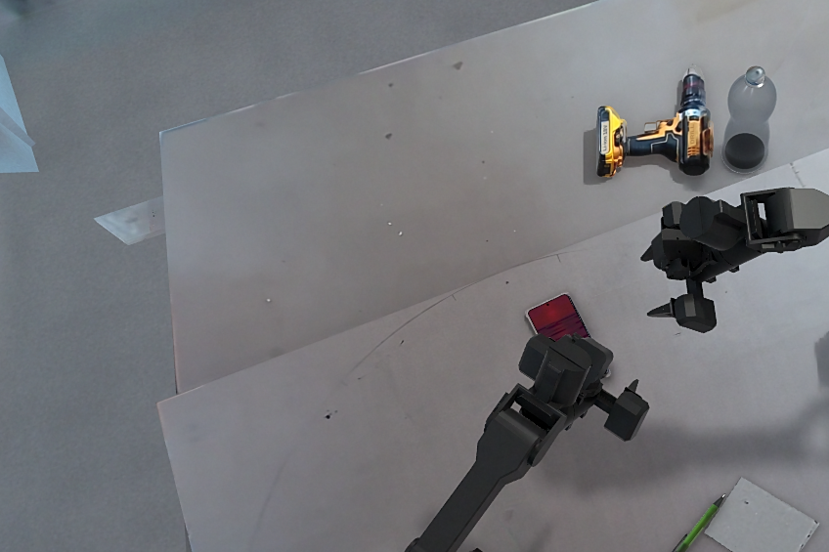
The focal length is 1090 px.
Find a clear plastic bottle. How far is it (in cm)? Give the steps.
Pixel: (752, 110)
Opposite edges: (728, 121), (769, 126)
Apparent size = sqrt((769 - 728)^2 + (126 - 121)^2) = 41 px
Actual size ≈ 6.9 cm
Depth = focal length * actual size / apparent size = 1090 * 6.9 / 41 = 183.4 cm
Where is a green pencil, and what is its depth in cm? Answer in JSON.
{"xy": [694, 532], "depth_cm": 167.9}
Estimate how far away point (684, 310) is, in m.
1.481
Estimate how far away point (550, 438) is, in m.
1.333
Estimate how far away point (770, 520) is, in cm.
167.8
